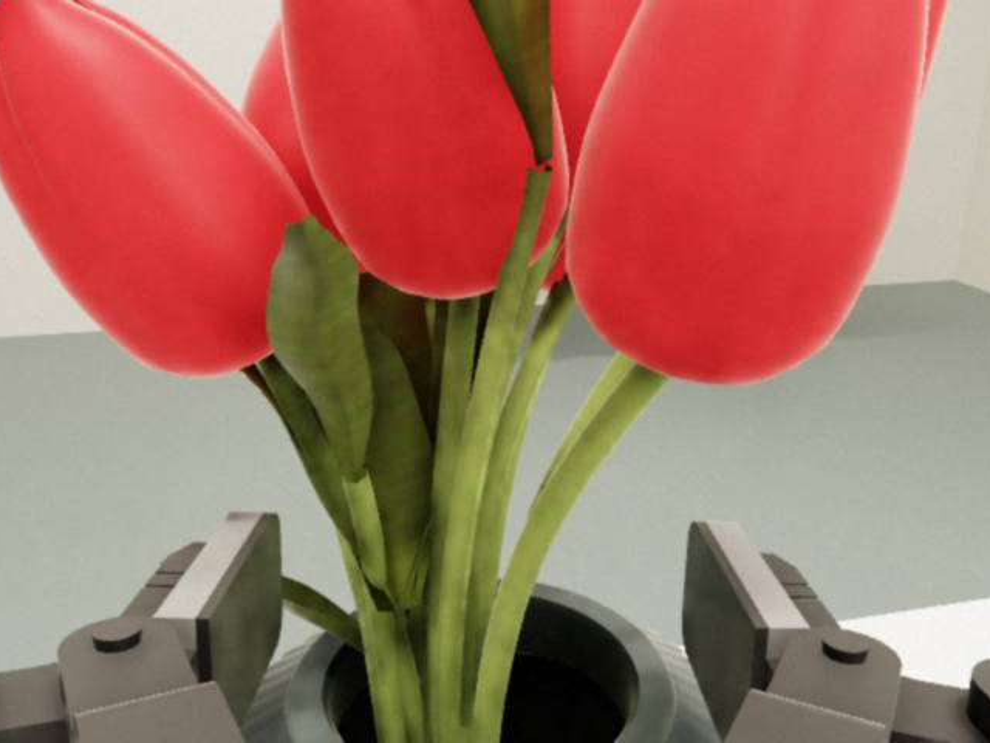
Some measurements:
Prompt: Is the point at (979, 650) less than 30 cm from the gripper's fingertips? (yes/no)
Response: no

Prompt: Is the point at (532, 638) less than 10 cm from the gripper's fingertips? (yes/no)
Response: yes

Prompt: Is the point at (407, 336) less than 8.2 cm from the gripper's fingertips? (yes/no)
Response: yes

